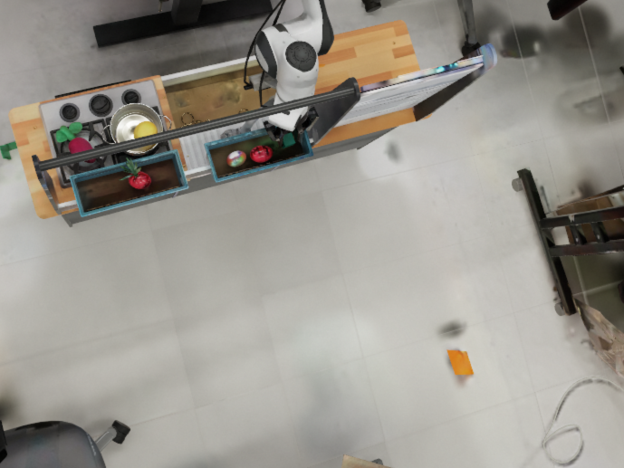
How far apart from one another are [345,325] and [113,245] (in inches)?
32.71

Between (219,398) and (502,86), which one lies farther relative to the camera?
(502,86)

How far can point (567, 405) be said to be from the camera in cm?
295.8

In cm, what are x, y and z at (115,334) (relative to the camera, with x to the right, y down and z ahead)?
(-63.6, 32.5, 259.6)

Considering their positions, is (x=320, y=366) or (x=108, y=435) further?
(x=320, y=366)

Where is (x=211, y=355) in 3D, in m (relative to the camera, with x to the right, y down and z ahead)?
(-0.334, 0.403, 2.664)

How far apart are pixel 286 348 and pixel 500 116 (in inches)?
46.45

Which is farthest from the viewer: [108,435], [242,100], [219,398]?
[219,398]

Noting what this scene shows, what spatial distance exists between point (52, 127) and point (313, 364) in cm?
121.3

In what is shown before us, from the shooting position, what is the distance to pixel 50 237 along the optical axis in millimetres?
2569

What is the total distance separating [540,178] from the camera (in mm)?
3000

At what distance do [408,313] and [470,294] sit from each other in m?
0.248

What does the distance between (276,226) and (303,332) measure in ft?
1.231

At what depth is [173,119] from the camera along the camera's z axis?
2206mm

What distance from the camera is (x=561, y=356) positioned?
2.966m

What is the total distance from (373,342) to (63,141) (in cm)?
130.3

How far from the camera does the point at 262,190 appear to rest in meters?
2.744

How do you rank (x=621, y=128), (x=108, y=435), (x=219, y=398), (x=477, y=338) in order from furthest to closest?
(x=621, y=128) > (x=477, y=338) > (x=219, y=398) > (x=108, y=435)

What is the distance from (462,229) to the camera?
2.910m

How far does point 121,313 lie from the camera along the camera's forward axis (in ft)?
8.547

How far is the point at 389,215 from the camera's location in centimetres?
284.7

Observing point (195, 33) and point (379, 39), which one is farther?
point (195, 33)

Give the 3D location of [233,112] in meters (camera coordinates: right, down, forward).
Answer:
(-0.223, -0.344, 2.255)
